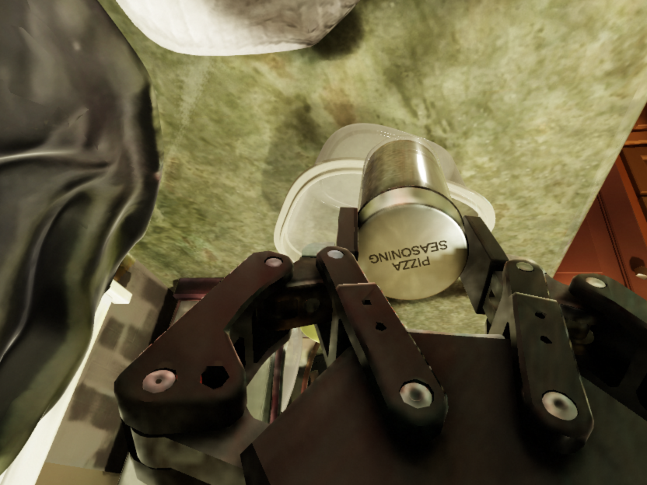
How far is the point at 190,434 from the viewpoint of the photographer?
7.8cm

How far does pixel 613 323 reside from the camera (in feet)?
0.388

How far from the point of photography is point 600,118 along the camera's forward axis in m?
0.352

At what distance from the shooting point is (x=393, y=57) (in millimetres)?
326

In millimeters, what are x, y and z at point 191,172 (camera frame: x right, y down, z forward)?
(-149, -80, 468)

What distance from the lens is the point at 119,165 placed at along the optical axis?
426mm

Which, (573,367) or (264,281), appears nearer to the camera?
(573,367)

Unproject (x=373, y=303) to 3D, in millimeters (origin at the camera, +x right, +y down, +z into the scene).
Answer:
(12, 14, 94)

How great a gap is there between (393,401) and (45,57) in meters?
0.372

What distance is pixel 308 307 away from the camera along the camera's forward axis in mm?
125

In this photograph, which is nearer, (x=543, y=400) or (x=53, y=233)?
(x=543, y=400)

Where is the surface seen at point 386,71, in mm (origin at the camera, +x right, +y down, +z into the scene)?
(51, -141, 336)

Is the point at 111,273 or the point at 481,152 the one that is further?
the point at 111,273

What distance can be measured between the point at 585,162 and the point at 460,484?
0.421 m

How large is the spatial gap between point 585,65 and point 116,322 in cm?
64.1

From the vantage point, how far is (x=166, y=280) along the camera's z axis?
713 millimetres

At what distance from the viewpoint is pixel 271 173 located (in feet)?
1.496

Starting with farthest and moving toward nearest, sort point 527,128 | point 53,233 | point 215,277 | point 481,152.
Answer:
point 215,277, point 53,233, point 481,152, point 527,128

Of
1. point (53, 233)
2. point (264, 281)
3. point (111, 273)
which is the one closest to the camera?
point (264, 281)

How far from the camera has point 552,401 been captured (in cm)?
7.2

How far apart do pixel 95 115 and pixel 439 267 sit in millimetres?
339

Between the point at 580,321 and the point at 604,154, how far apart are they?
347 millimetres

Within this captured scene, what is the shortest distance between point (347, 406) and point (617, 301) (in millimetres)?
81
